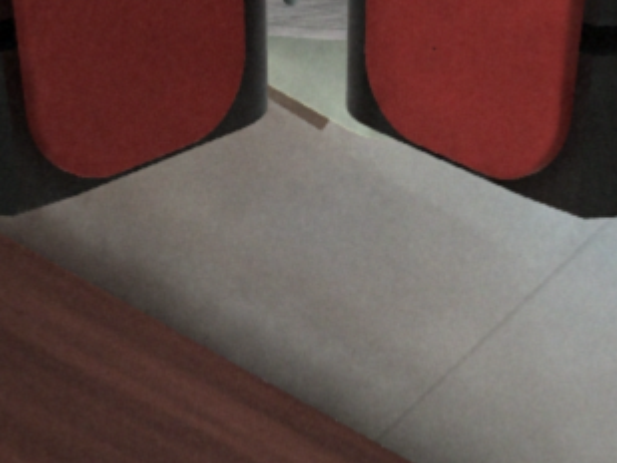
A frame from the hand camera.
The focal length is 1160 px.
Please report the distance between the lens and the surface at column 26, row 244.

Around 49 inches.

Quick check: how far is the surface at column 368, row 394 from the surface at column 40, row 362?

Around 15 inches.

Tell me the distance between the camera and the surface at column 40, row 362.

Around 42 inches.

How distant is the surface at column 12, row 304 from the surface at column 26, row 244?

Around 6 inches.

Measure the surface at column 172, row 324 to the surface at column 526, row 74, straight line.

Around 46 inches.

